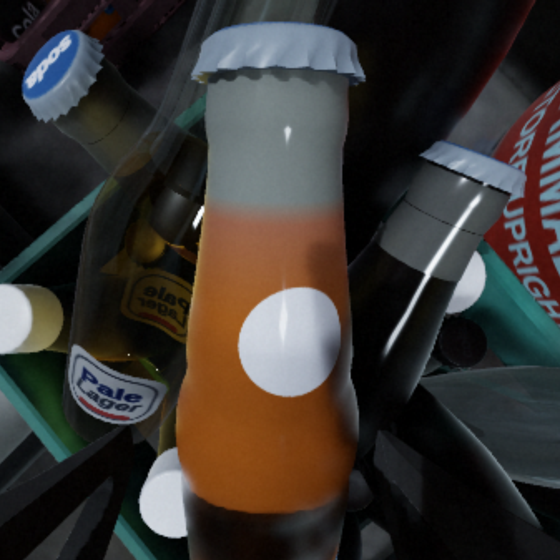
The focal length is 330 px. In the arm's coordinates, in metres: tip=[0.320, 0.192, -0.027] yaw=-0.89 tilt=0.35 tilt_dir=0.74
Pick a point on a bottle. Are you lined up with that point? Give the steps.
Bottle: pixel (5, 329)
Where the gripper would land: (257, 416)
Error right in the picture ≈ -0.106 m
Error up in the picture ≈ 0.032 m
Picture right, in the arm's axes = (cos(yaw), sin(yaw)) = (cos(-0.89), sin(-0.89)) = (0.629, -0.777)
Picture up, in the arm's axes = (-sin(yaw), cos(yaw)) = (0.777, 0.629)
Move = error right × picture right + error up × picture up = -0.106 × (0.629, -0.777) + 0.032 × (0.777, 0.629) = (-0.042, 0.102) m
New position = tip + move = (0.320, 0.192) + (-0.042, 0.102) = (0.278, 0.294) m
Distance to move = √((-0.042)² + 0.102²) = 0.110 m
Lined up (within 0.02 m)? 0.110 ≥ 0.02, so no
